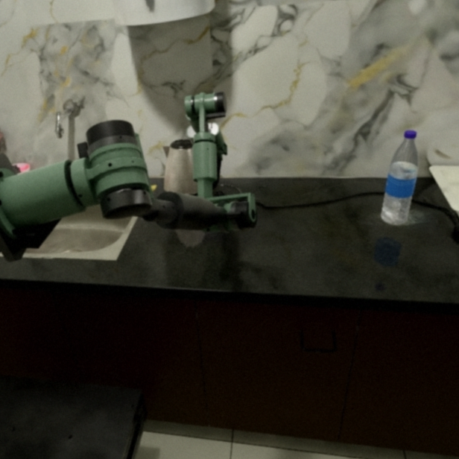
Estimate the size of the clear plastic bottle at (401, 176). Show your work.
True size ≈ 26.9 cm
Endpoints: (392, 224), (409, 138)
Size in pixels = √((409 − 392)² + (224 − 138)²) = 88 px
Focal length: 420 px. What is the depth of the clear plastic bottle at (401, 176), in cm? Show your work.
Depth = focal length × true size ÷ size in pixels = 420 × 26.9 ÷ 88 = 128.4 cm
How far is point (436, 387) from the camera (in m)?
1.203
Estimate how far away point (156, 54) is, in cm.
144.9
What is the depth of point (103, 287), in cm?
117.9
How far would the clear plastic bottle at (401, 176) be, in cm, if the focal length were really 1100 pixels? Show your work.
Depth = focal length × true size ÷ size in pixels = 1100 × 26.9 ÷ 88 = 336.2 cm
